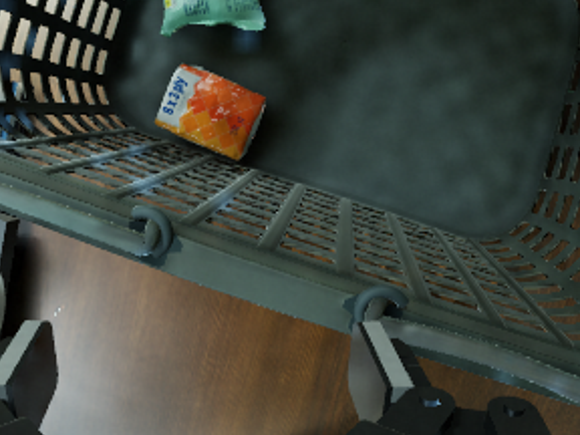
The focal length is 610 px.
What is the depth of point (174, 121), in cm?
45.9
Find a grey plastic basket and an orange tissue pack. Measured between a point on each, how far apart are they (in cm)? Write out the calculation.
Grey plastic basket: at (458, 29), depth ≈ 43.5 cm
Orange tissue pack: at (184, 109), depth ≈ 45.7 cm
Gap in the image plane ≈ 22.6 cm
Depth gap = 45.7 − 43.5 = 2.2 cm
Total distance = √(gap in the image plane² + depth gap²) = √(22.6² + 2.2²) = 22.7 cm
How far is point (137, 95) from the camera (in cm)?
48.8
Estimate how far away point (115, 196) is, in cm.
26.5
